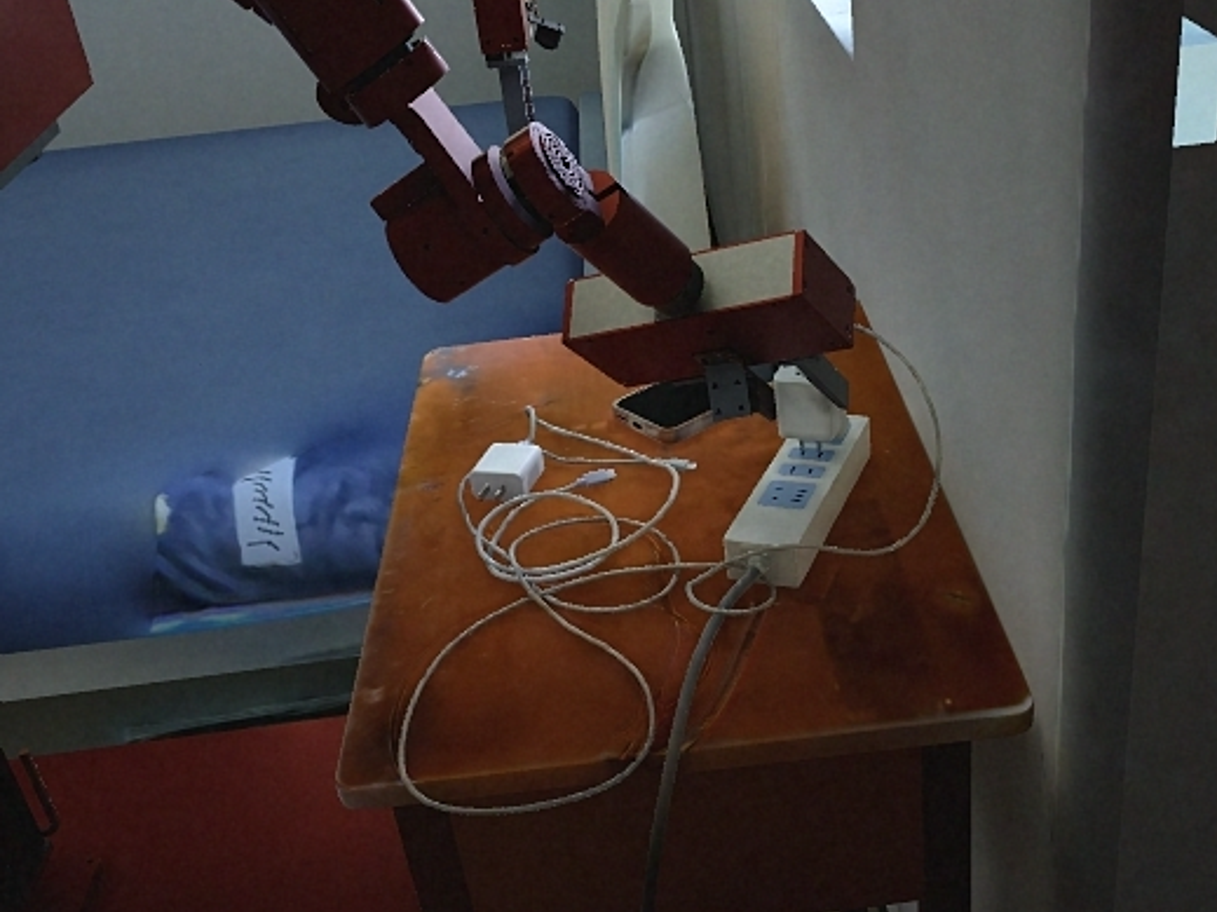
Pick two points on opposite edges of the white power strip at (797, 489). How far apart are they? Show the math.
Physical size ≈ 5.9 cm
Edge pixels: (766, 469), (838, 515)
Size in pixels = √((838 − 766)² + (515 − 469)²) = 85 px
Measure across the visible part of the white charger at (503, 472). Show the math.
Physical size ≈ 5.2 cm
Edge pixels: (471, 472), (541, 472)
Size in pixels = 541 − 471 = 70 px
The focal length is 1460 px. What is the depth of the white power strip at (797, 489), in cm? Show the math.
Distance from the camera = focal length × physical size ÷ size in pixels = 1460 × 5.9 ÷ 85 = 101.3 cm
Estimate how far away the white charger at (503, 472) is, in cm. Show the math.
Distance from the camera = focal length × physical size ÷ size in pixels = 1460 × 5.2 ÷ 70 = 108.5 cm
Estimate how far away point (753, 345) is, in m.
0.878
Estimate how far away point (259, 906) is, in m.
1.429
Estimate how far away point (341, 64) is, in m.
0.687
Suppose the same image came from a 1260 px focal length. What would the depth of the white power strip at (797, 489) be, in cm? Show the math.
Distance from the camera = focal length × physical size ÷ size in pixels = 1260 × 5.9 ÷ 85 = 87.5 cm
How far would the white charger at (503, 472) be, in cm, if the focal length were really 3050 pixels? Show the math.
Distance from the camera = focal length × physical size ÷ size in pixels = 3050 × 5.2 ÷ 70 = 226.6 cm
